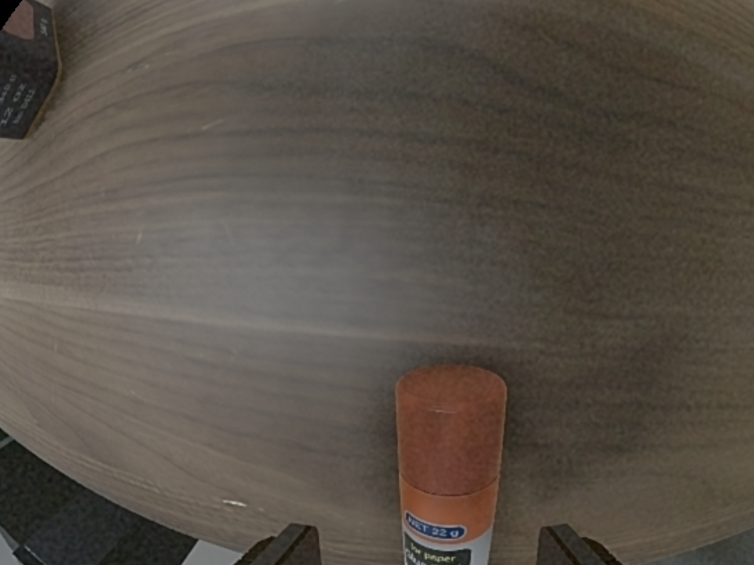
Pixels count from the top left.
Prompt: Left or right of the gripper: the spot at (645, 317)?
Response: Right, that's it.

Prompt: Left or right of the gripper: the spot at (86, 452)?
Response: Left, that's it.

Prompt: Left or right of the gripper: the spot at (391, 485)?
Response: Left, that's it.

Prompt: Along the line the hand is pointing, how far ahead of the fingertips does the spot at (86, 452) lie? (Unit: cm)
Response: That'd be 3.2 centimeters.

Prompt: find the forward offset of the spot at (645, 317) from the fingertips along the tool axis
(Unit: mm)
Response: I'd say 7 millimeters.

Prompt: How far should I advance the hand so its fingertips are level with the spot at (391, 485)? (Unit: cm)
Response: It's 2.7 centimeters.

